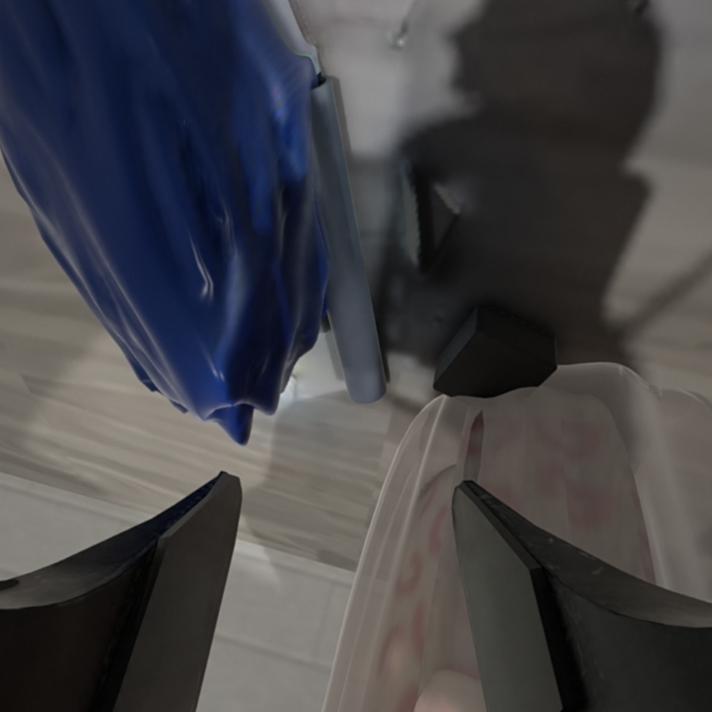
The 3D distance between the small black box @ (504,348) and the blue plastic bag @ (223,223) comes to 15.4cm.
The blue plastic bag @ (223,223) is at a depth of 14.3cm.
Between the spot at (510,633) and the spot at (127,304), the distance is 14.2cm.
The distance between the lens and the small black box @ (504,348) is 24.7cm.
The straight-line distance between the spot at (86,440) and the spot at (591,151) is 45.9cm.
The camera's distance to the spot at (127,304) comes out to 16.4cm.
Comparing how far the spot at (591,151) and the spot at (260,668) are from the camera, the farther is the spot at (260,668).
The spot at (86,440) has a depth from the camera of 46.4cm.
